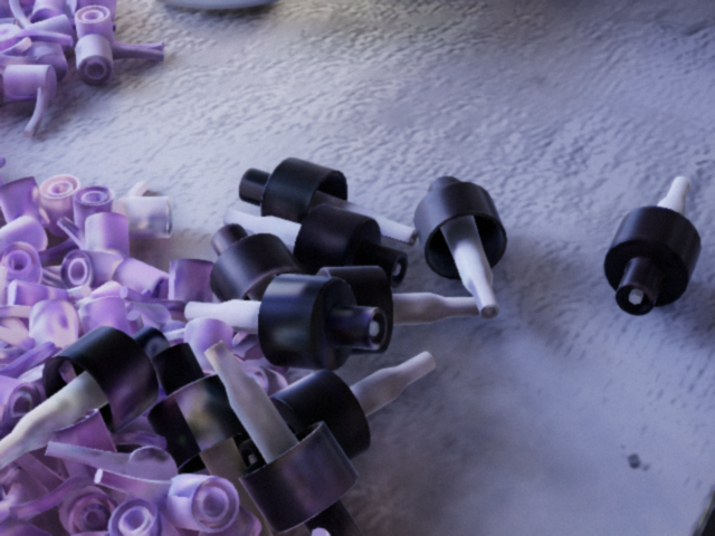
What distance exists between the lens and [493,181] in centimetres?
63.4

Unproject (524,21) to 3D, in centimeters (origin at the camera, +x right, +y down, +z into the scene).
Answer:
(7.6, -11.2, 73.0)

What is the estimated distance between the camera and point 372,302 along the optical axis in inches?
21.12

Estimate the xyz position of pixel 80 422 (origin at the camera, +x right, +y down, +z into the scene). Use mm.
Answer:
(-81, 45, 471)

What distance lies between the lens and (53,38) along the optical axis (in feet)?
2.295

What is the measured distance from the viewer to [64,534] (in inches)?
19.02

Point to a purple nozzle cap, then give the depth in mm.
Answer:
(92,49), 695 mm

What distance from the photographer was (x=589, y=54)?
0.705 m

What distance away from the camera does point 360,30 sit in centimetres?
73.0

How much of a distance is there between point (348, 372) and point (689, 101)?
215 mm

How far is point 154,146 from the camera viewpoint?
0.664 m

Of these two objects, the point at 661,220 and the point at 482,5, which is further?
the point at 482,5

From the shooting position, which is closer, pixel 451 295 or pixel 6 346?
pixel 6 346

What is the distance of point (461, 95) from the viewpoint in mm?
684

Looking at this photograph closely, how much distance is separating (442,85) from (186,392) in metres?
0.256

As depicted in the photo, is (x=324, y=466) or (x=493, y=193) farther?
(x=493, y=193)

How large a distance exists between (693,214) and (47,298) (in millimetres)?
244

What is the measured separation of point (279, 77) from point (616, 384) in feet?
0.775

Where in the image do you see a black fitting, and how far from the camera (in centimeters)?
(311, 337), 50.3 centimeters
